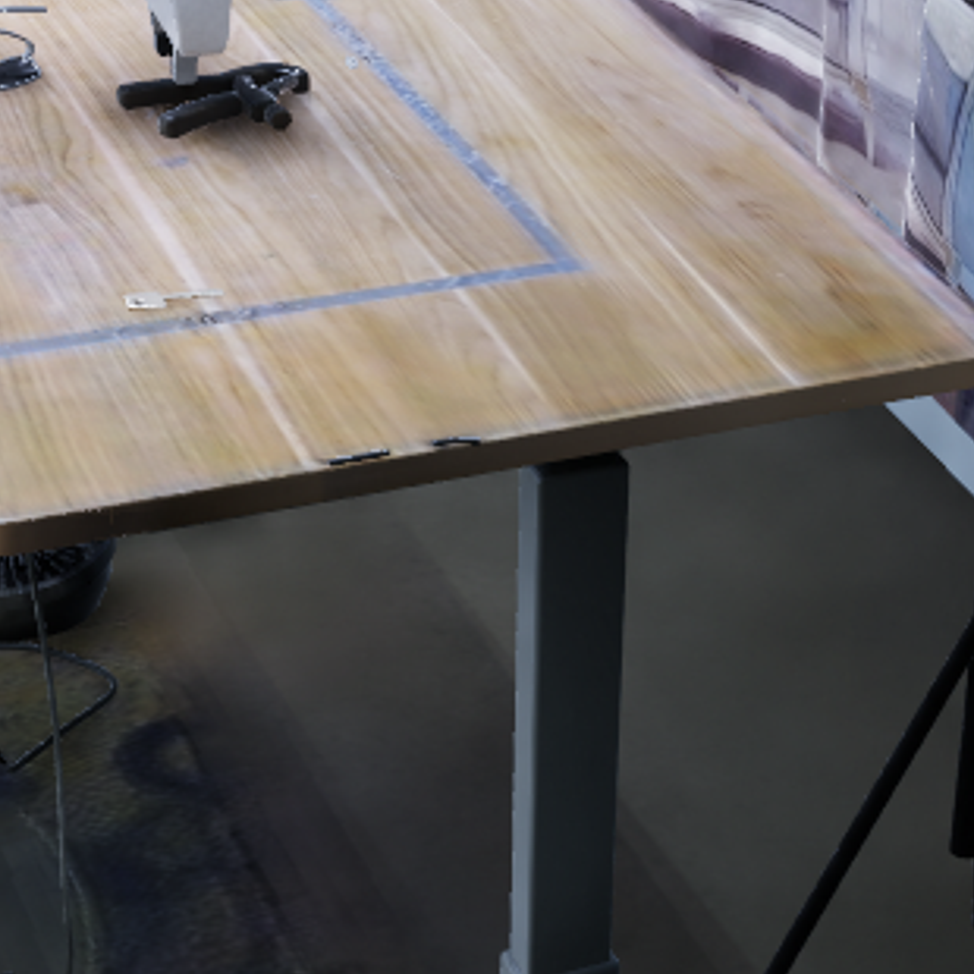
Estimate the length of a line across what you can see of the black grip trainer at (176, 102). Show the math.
True size ≈ 12.5 cm
Endpoints: (119, 106), (276, 96)
Size in pixels = sqrt((276 - 119)^2 + (106 - 96)^2) = 157 px
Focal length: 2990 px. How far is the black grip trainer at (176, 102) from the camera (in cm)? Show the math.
Depth = focal length * true size / size in pixels = 2990 * 12.5 / 157 = 238.1 cm
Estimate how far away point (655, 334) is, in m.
2.116
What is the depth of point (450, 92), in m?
2.479
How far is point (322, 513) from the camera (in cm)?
355.5
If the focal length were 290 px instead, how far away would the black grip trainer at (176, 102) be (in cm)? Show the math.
Depth = focal length * true size / size in pixels = 290 * 12.5 / 157 = 23.1 cm
